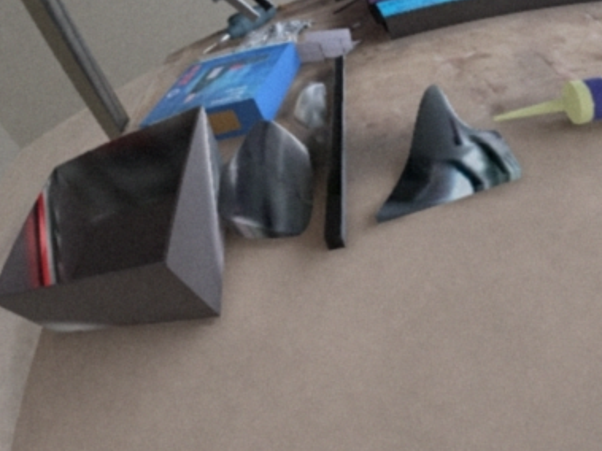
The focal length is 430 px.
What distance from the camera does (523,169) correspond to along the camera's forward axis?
364 mm

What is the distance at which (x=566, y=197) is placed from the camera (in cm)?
32.4

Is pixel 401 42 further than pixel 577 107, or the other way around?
pixel 401 42

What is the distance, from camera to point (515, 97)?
0.442 m

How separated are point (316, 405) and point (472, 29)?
23.55 inches

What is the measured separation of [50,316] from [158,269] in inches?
8.56

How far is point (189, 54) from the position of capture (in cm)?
103.5

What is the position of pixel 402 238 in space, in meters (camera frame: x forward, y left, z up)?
(0.362, -0.087, -0.011)

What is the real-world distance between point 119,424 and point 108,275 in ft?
0.483

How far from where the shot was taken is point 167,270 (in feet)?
0.932

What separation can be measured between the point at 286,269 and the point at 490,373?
201 millimetres

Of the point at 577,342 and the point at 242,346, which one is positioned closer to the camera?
the point at 577,342

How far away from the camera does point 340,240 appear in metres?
0.373

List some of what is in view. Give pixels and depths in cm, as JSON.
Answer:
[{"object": "dark curved shard", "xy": [450, 165], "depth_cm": 38.7}, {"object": "dark gray crate", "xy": [115, 231], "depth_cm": 55.2}, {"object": "dark gray curved scrap", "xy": [266, 204], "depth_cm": 43.2}]

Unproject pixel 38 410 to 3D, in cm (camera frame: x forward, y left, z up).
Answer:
(38.5, 29.4, -19.5)

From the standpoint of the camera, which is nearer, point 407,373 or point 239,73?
point 407,373

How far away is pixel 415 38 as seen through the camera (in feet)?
2.073

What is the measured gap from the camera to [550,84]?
1.437 feet
